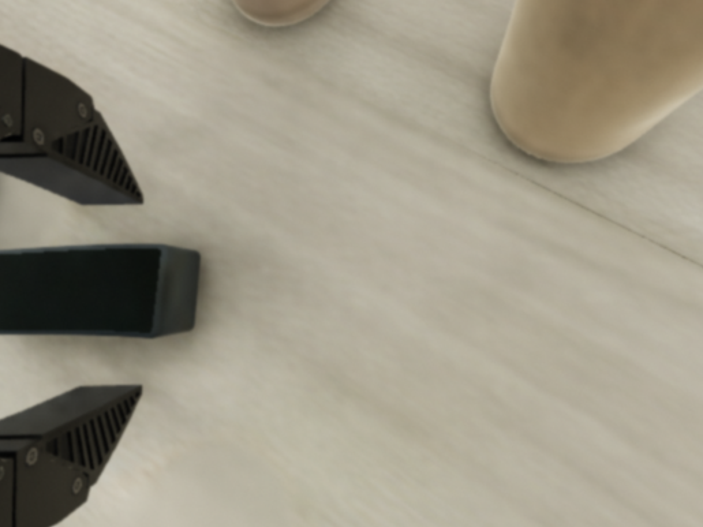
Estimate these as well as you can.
How far would I have to move to get from the spot at (x=694, y=180) to the black rectangular block at (x=34, y=276) in a straight line, in meters? Number only.
Answer:
0.287
Which lies at a shorter distance from the camera: the spot at (x=339, y=370) or the spot at (x=580, y=116)?
Answer:
spot at (x=580, y=116)
The spot at (x=680, y=514) vs the spot at (x=180, y=206): is the first one nearer the camera? (yes/no)
Answer:
yes
